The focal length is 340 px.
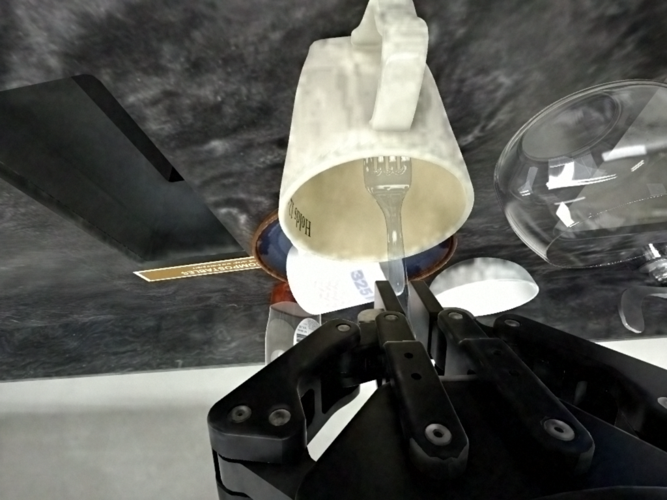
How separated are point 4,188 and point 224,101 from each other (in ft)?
0.767

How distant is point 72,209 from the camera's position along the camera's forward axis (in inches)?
13.81

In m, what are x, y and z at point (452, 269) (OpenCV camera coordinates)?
(0.151, 0.025, 0.427)

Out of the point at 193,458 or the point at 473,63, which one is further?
the point at 193,458

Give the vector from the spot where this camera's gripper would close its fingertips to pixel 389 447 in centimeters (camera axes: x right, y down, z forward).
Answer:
(-2.0, 1.9, -9.7)

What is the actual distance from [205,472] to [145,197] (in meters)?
0.406

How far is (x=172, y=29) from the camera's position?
0.188 m

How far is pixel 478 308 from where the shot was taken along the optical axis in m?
0.508

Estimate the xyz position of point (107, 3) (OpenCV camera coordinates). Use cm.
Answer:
(-11.8, -12.9, 17.6)

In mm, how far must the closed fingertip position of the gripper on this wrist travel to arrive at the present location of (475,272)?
270

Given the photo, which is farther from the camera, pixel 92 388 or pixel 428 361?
pixel 92 388

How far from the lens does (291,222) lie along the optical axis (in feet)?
0.574

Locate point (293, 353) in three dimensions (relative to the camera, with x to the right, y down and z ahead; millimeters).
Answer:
(-12, 32, 104)

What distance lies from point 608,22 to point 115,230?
0.483 meters

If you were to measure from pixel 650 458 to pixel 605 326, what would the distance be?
51.5 centimetres

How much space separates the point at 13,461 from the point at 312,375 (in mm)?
749

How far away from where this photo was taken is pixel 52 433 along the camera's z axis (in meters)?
0.558

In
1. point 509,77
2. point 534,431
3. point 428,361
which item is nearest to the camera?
point 534,431

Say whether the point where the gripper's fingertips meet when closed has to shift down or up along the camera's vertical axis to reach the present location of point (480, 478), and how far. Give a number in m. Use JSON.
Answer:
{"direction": "down", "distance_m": 0.020}

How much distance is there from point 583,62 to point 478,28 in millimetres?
79

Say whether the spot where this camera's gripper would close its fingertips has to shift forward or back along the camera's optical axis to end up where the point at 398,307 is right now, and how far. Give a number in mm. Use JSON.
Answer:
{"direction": "back", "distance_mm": 33}

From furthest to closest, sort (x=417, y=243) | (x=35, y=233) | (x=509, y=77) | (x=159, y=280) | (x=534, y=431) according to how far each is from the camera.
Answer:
(x=159, y=280) > (x=35, y=233) > (x=509, y=77) > (x=417, y=243) > (x=534, y=431)

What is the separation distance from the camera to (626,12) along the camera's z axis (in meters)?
0.188

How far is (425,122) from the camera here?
13.7cm

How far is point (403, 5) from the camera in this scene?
0.393 feet

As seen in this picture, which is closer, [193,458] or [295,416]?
[295,416]

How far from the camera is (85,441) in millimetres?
543
